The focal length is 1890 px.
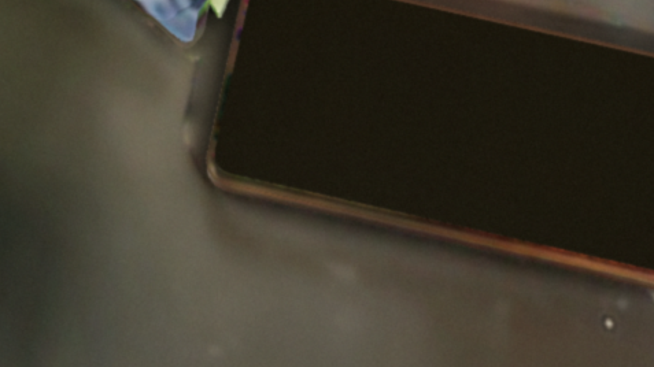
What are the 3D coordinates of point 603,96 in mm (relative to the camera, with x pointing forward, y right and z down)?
(684, 100, -31)

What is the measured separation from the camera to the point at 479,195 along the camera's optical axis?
673mm

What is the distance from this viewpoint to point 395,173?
0.68 metres

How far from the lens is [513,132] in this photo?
680 mm

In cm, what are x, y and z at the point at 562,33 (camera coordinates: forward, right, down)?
(69.2, 8.6, -5.5)

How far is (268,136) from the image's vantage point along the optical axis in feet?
2.23

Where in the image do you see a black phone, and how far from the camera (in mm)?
[623, 149], 678 mm

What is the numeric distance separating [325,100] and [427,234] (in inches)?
2.39

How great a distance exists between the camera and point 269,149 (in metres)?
0.68

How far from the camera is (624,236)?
66.9 cm

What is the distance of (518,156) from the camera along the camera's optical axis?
677 mm

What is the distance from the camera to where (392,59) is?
0.69 m

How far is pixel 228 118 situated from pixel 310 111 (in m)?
0.03

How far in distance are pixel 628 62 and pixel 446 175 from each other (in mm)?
80
